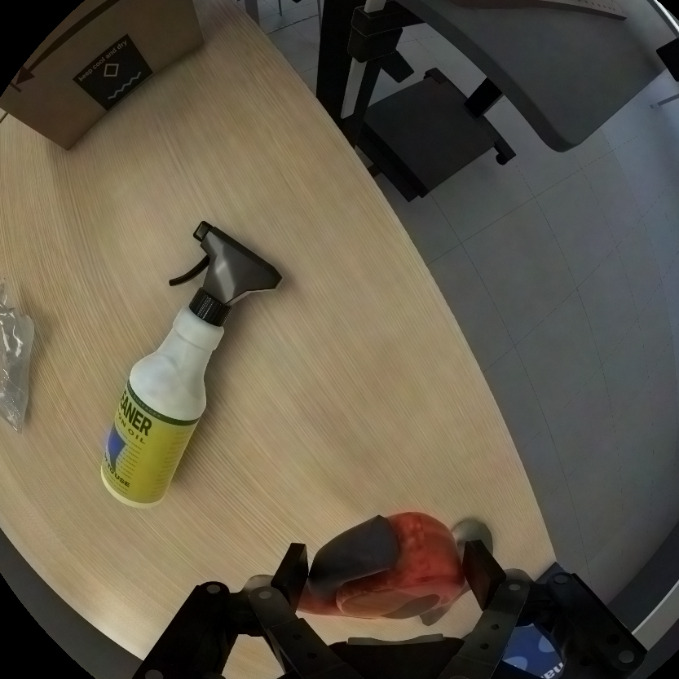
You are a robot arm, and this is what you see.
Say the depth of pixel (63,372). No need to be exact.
24 cm
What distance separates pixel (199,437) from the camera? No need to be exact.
26 cm
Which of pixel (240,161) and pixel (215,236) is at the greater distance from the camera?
pixel (240,161)
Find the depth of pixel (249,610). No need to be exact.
8 cm
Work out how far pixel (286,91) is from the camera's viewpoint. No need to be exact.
23 cm
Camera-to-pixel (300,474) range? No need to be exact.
28 cm
